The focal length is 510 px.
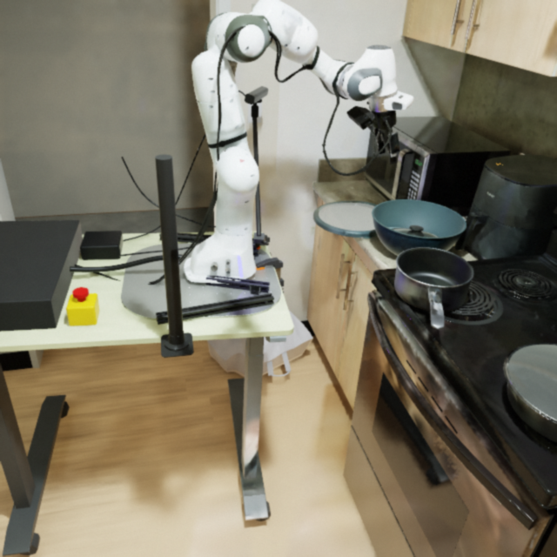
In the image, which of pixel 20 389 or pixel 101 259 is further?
pixel 20 389

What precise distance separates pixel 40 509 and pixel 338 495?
41.62 inches

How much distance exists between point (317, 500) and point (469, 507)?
33.79 inches

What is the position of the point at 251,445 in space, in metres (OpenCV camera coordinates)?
(-0.090, 0.568, 1.747)

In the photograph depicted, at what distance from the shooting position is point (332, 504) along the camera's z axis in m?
1.856

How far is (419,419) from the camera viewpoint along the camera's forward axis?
1304 millimetres

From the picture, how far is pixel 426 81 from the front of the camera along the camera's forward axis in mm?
2134

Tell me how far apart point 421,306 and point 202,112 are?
749 mm

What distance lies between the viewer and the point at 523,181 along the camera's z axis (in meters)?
1.498

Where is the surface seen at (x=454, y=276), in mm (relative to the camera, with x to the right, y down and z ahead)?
(481, -6, 1400)

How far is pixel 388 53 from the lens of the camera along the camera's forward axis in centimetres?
144.8

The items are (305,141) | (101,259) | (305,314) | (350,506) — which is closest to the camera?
(101,259)

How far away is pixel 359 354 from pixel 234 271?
0.698 metres

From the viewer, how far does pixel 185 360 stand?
2.489 meters

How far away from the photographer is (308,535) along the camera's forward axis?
1.749 meters

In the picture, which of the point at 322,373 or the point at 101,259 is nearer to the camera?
the point at 101,259

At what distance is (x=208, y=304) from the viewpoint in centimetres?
141.0
